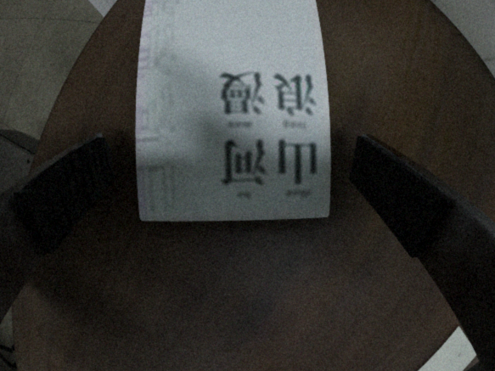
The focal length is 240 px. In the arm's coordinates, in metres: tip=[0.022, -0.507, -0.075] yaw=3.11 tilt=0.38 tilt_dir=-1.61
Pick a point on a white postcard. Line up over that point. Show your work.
White postcard: pixel (220, 29)
Where the gripper would land: (231, 155)
Error right in the picture: about -0.007 m
Error up in the picture: about 0.064 m
Picture right, in the arm's axes = (cos(yaw), sin(yaw)) = (cos(3.11), sin(3.11)) = (-1.000, 0.032)
Picture up, in the arm's axes = (-sin(yaw), cos(yaw)) = (-0.032, -1.000)
Move = error right * picture right + error up * picture up = -0.007 * (-1.000, 0.032) + 0.064 * (-0.032, -1.000) = (0.005, -0.064) m
New position = tip + move = (0.022, -0.507) + (0.005, -0.064) = (0.027, -0.571) m
Distance to move = sqrt(0.005^2 + (-0.064)^2) = 0.064 m
Lined up before the move (within 0.02 m)? 0.064 >= 0.02, so no
